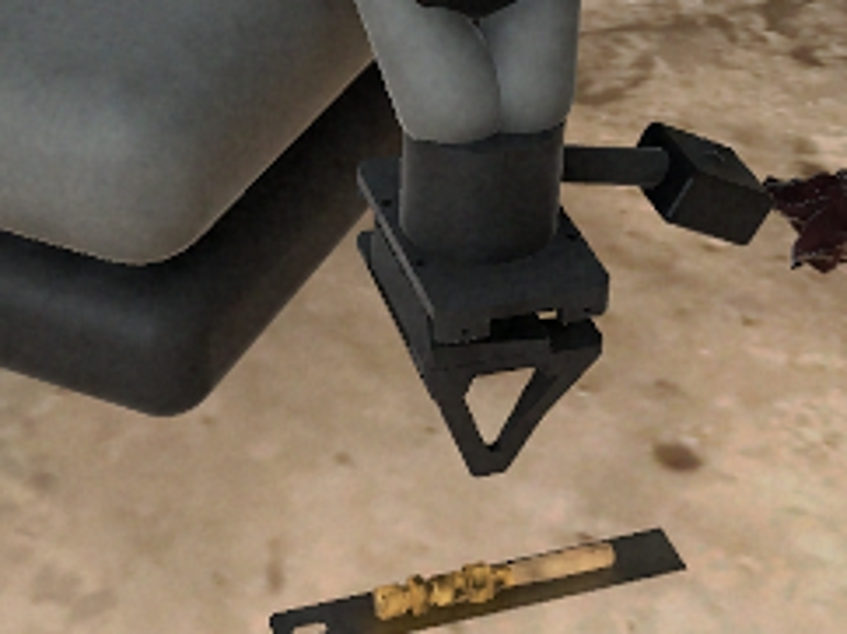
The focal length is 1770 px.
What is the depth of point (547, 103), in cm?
59.5
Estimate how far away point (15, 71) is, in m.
0.724
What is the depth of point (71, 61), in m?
0.724
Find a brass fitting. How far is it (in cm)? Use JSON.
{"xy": [467, 586], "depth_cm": 76.1}
